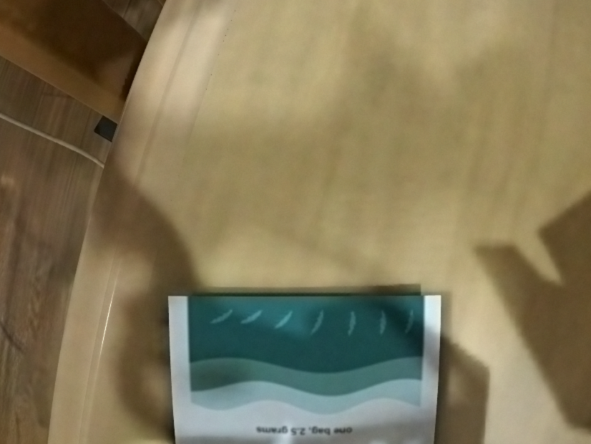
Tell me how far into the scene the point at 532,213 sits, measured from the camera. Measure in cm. 11.0 centimetres
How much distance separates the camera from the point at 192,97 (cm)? 11.4 centimetres
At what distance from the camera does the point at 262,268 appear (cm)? 11.0 centimetres
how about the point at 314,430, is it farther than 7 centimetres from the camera Yes
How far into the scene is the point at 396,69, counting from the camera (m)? 0.114 metres
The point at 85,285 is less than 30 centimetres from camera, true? Yes
